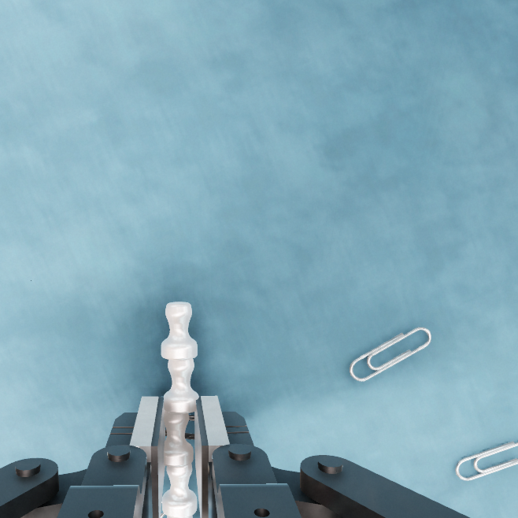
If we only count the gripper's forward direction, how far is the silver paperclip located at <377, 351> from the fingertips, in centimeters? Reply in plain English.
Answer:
The silver paperclip located at <377, 351> lies ahead of the gripper tips, along the gripper axis, by 1.8 centimeters.
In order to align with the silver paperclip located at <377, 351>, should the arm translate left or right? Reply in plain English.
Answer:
Relative to the end effector, the silver paperclip located at <377, 351> falls on the right.
